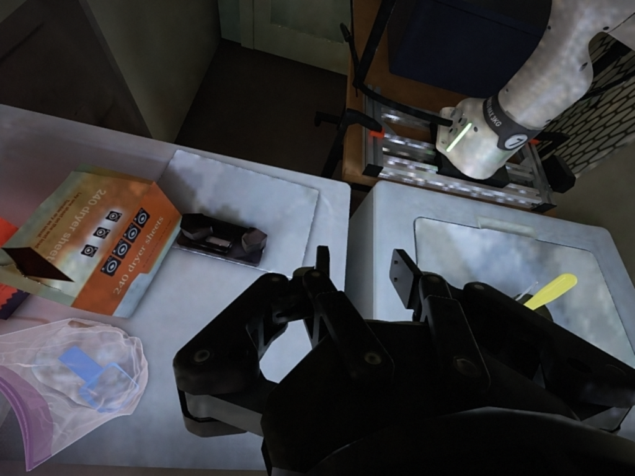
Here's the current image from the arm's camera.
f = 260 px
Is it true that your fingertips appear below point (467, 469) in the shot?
No.
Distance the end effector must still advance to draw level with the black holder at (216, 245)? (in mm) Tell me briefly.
Approximately 245 mm.
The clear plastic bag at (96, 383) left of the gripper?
yes
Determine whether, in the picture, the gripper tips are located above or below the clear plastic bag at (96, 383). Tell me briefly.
The gripper tips appear above the clear plastic bag at (96, 383) in the picture.
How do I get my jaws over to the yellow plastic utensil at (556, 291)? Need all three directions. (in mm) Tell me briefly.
Move 349 mm right, 148 mm down and 193 mm forward.
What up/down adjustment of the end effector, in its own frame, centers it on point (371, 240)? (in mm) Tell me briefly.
It's 131 mm down in the gripper's frame.
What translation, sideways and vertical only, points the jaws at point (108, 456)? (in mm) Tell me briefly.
Adjust 287 mm left and 294 mm down.
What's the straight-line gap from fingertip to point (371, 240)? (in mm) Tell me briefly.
roughly 404 mm
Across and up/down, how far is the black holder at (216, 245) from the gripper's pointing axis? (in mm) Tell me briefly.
Move 196 mm left and 89 mm down.
